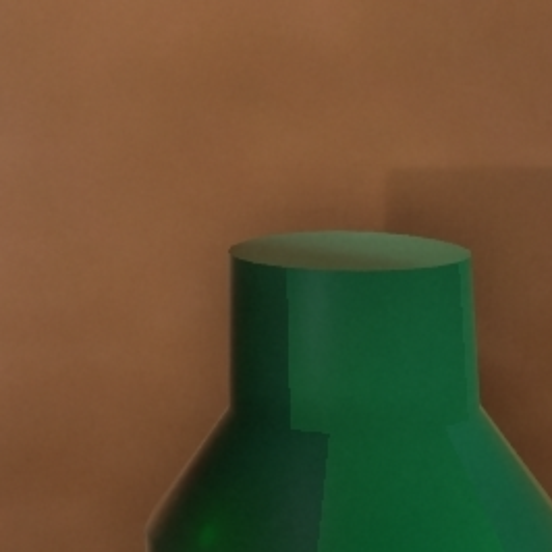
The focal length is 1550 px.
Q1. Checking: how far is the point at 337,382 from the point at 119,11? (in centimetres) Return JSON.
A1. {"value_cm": 3.9}

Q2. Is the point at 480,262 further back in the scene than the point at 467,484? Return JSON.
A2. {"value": true}

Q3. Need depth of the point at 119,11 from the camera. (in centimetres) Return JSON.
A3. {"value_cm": 11.6}

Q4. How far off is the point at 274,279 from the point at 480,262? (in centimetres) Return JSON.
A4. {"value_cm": 3.2}

